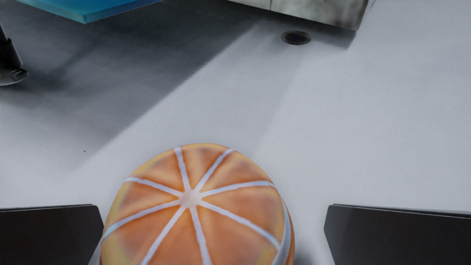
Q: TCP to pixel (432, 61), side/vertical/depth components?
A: 144 millimetres to the right, 15 millimetres up, 129 millimetres forward
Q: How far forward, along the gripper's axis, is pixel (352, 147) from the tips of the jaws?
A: around 52 millimetres
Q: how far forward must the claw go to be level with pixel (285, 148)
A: around 51 millimetres
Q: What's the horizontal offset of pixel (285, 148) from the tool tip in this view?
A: 32 millimetres to the right
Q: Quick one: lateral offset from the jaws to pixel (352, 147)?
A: 65 millimetres to the right
